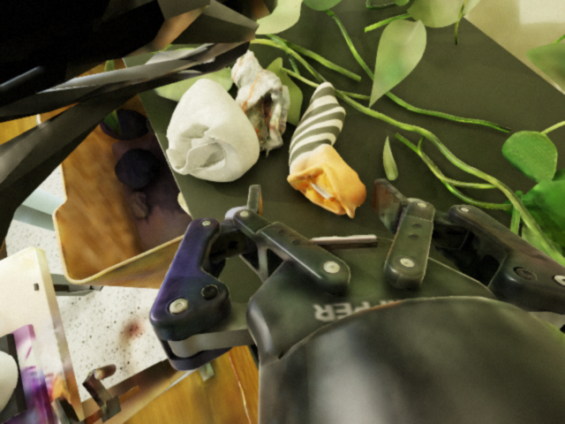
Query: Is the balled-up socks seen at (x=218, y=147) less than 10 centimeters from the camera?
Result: No
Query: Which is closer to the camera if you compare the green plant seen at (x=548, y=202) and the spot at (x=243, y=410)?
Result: The green plant seen at (x=548, y=202)
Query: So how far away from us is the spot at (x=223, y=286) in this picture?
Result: 7.8 centimeters
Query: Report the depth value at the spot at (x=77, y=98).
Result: 3.6 centimeters
